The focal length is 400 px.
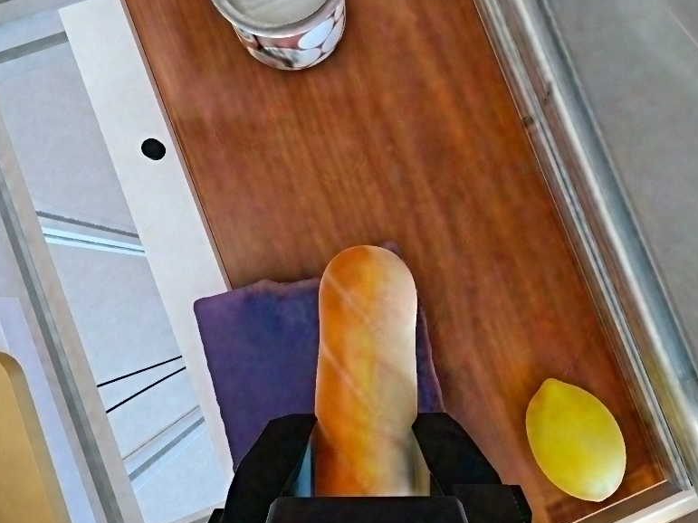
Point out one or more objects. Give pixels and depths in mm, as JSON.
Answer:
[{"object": "yellow lemon", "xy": [591, 460], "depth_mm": 161}, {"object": "bread", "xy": [356, 441], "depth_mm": 114}]

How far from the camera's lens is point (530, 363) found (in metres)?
0.203

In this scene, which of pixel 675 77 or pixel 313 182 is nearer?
pixel 675 77

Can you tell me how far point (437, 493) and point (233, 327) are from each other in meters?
0.132

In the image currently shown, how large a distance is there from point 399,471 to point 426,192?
140 mm

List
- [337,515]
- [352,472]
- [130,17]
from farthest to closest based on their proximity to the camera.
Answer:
1. [130,17]
2. [352,472]
3. [337,515]

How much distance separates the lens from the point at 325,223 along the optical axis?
0.213m

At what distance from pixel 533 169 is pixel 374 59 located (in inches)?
4.10

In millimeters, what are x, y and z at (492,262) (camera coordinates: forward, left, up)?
(208, -76, -1)

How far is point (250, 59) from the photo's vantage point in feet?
0.723

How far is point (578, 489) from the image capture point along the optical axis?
167mm

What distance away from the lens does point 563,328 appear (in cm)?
20.4

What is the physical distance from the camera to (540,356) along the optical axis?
0.668ft

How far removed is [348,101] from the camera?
21.7 cm

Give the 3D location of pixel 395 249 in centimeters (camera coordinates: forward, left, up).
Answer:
(20.4, -2.4, 0.6)

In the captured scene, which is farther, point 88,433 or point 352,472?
point 88,433

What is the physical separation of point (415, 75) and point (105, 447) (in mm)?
240

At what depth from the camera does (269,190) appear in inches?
8.47
